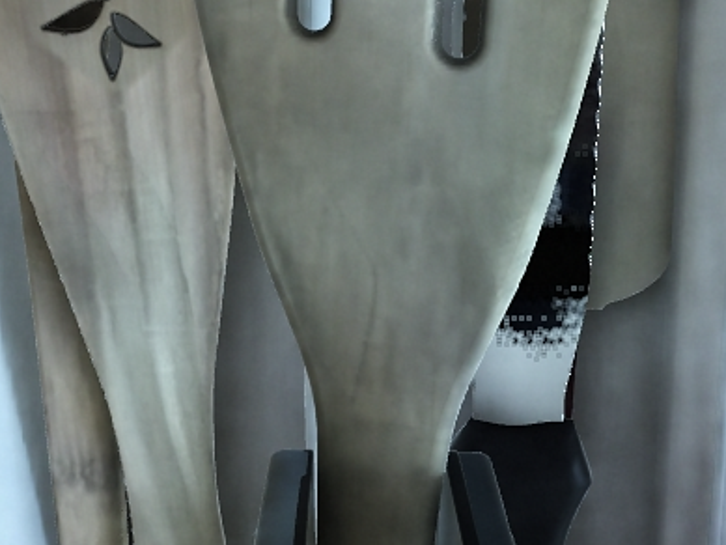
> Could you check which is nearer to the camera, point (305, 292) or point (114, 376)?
point (305, 292)
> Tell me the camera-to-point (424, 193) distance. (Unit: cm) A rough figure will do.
13
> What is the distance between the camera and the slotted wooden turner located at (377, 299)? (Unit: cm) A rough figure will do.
14
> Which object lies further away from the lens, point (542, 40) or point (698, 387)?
point (698, 387)
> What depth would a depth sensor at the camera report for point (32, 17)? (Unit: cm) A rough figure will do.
21
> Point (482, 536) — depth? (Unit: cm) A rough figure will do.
13
